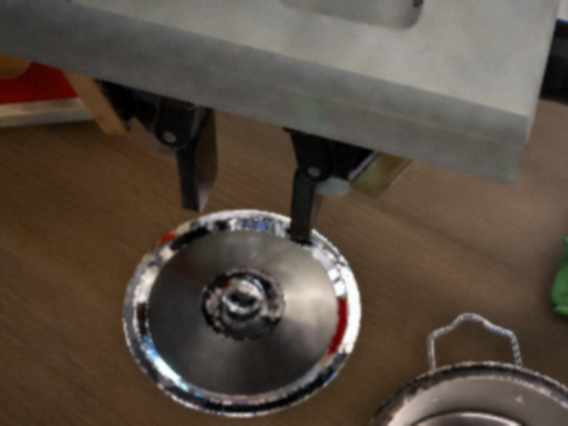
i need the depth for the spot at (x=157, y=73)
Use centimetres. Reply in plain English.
It's about 14.2cm away.
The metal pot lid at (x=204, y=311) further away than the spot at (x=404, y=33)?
Yes
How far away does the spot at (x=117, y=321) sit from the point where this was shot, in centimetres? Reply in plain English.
The spot at (x=117, y=321) sits about 36.6cm away.
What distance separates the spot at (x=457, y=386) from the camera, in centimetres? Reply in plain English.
I'd say 32.7cm.
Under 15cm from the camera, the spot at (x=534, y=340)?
No
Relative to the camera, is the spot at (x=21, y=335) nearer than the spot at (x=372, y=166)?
No
